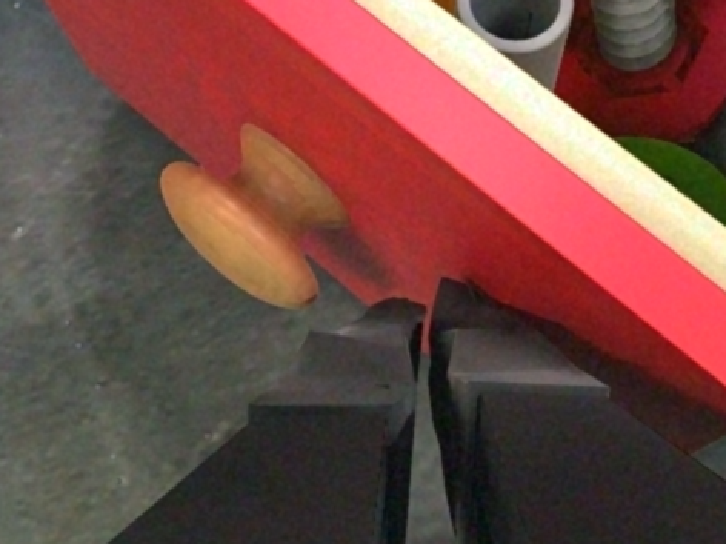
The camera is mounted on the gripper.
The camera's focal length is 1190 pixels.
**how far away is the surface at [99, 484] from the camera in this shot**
about 19.5 cm

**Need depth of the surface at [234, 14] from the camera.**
about 11.2 cm

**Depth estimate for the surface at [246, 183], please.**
about 14.4 cm

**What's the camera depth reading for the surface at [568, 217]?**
about 10.0 cm

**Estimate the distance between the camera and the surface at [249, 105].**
about 13.8 cm

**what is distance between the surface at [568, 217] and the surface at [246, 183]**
about 5.4 cm

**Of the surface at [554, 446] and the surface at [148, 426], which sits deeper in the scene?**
the surface at [148, 426]

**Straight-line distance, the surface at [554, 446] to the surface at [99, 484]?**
about 12.1 cm

